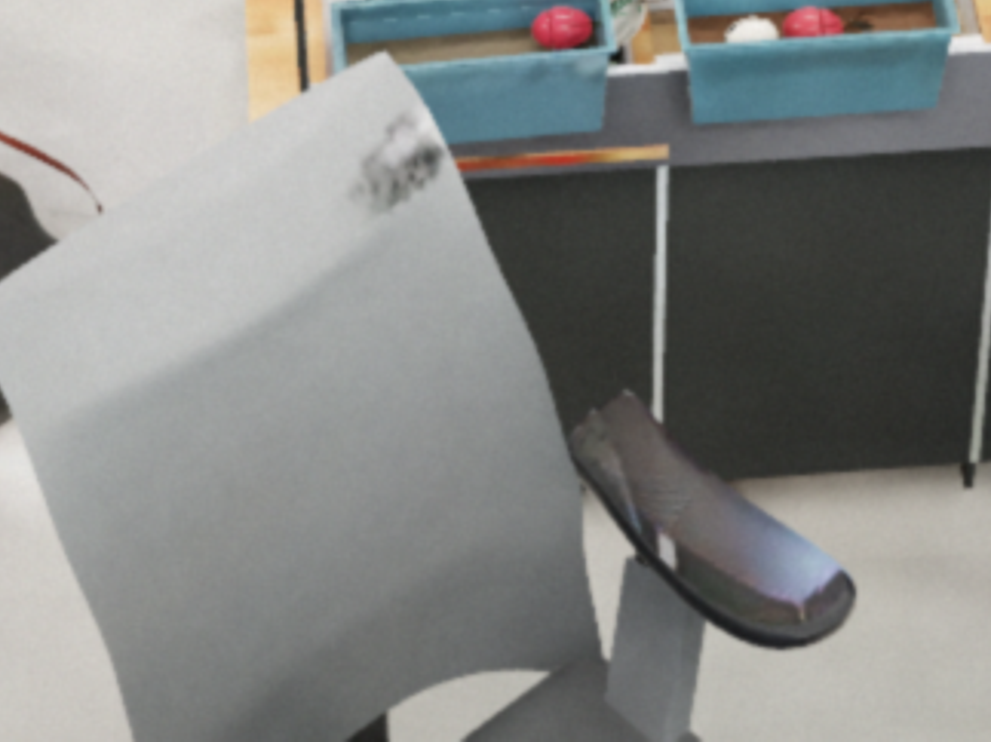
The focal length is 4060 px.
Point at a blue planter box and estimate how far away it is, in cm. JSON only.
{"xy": [759, 68], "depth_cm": 378.6}
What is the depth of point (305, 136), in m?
3.269
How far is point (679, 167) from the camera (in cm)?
392.8
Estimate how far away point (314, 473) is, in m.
3.298
